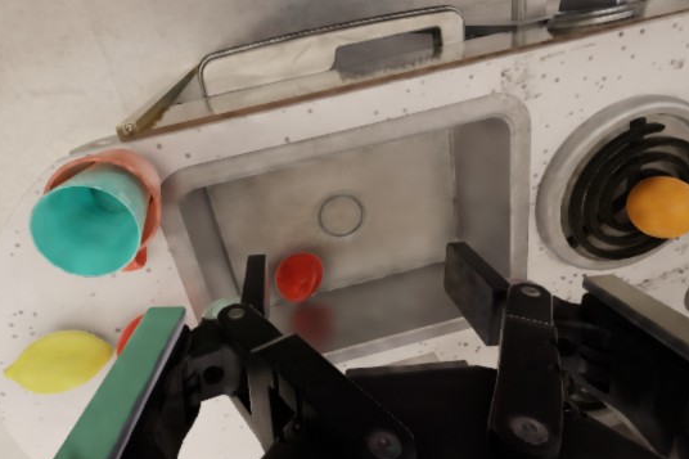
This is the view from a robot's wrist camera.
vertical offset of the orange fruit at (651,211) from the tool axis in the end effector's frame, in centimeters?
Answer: 1.8 cm down
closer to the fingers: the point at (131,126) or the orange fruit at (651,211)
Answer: the point at (131,126)
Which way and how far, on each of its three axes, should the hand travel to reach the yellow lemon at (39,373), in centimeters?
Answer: 17.9 cm left / 10.7 cm down / 6.6 cm forward
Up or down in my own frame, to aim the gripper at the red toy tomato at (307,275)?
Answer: down
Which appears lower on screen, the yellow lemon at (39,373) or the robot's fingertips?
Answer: the yellow lemon at (39,373)
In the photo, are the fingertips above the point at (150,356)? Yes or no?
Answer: yes
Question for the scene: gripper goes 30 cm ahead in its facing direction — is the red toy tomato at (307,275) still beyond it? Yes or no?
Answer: no
